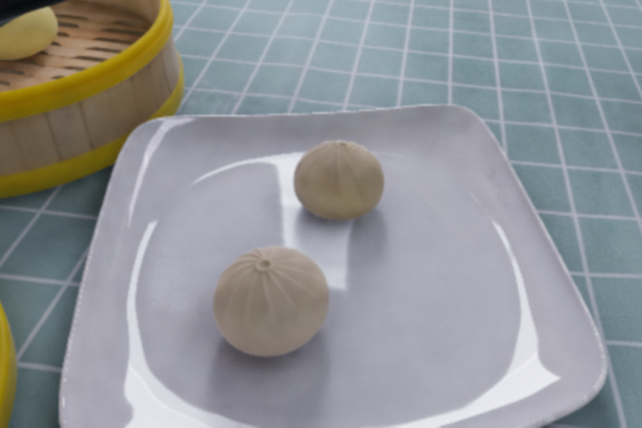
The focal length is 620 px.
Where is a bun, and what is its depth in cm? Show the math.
Location: (249, 297)
Endpoints: (230, 342), (312, 259)
Size in pixels = sqrt((312 - 230)^2 + (342 - 259)^2) = 117 px
Actual size ≈ 5.0 cm
Depth = focal length * actual size / size in pixels = 620 * 5.0 / 117 = 26.5 cm
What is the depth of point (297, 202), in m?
0.36
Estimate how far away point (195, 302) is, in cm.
30.3
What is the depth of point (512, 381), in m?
0.28
